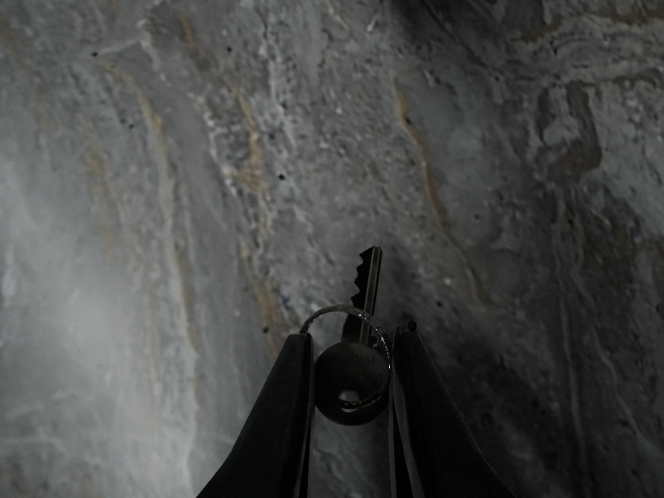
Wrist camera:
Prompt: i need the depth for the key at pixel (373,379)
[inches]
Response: The camera is 4.2 inches from the key at pixel (373,379).

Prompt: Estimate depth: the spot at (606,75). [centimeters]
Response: Roughly 15.2 centimeters.

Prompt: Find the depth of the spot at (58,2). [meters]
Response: 0.145 meters, roughly.

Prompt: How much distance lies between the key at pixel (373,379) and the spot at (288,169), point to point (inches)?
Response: 2.5 inches or so.

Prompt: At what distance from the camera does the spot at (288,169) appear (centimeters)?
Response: About 14.5 centimeters from the camera.

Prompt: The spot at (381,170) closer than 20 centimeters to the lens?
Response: yes

